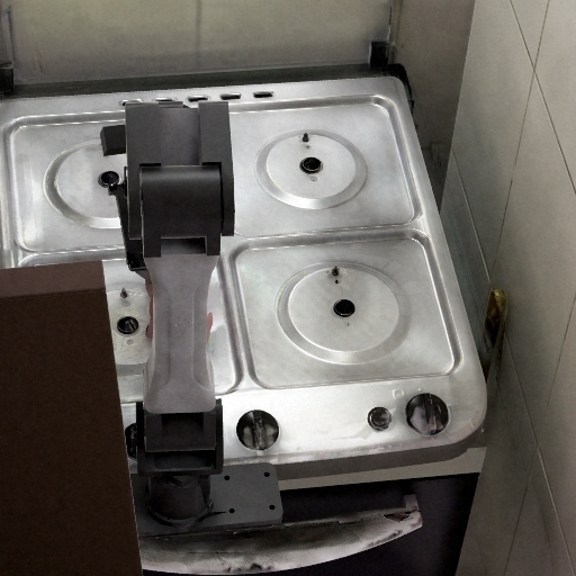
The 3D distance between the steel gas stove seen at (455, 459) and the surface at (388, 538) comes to 0.11 metres.
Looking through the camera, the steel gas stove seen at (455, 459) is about 2.09 metres away.
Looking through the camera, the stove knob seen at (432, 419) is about 2.04 metres away.
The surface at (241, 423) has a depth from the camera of 2.02 metres.
